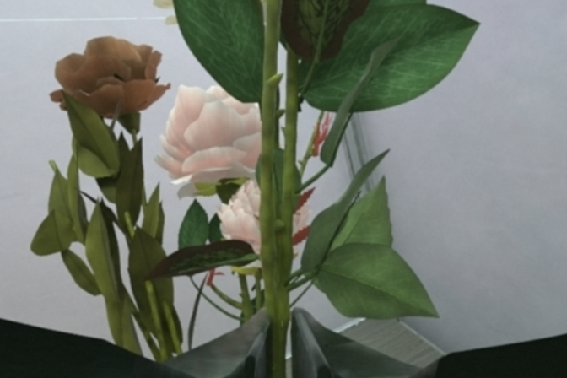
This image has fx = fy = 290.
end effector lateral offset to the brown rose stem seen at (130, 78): left 0.078m
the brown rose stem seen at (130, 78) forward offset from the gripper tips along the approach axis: 0.082m
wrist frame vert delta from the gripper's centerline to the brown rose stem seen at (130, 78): up 0.062m
